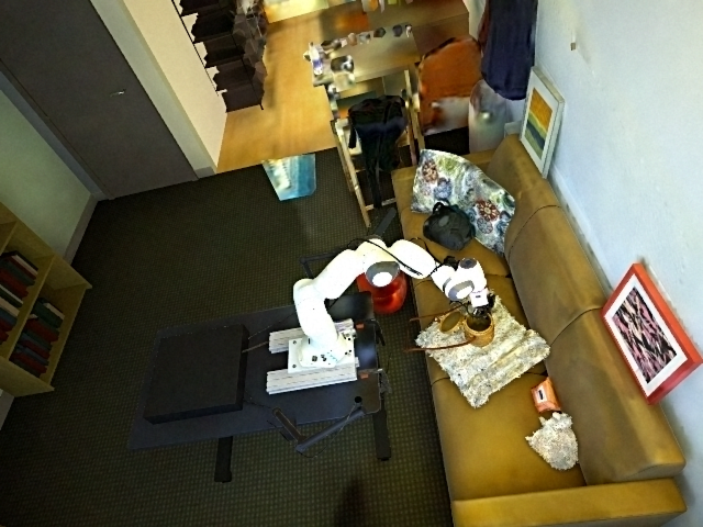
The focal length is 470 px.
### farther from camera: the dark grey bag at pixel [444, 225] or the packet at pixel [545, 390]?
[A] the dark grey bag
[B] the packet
A

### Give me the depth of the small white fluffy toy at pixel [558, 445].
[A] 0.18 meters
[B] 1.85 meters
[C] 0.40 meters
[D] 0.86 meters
B

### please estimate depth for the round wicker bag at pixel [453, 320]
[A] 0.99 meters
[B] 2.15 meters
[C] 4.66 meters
B

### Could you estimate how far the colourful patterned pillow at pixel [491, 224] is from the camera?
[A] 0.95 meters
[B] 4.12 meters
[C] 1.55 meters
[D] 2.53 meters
D

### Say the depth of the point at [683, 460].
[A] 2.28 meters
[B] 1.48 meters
B

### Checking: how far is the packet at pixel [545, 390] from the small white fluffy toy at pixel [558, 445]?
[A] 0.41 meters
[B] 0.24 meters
B

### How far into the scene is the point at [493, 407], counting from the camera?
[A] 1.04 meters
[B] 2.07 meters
B

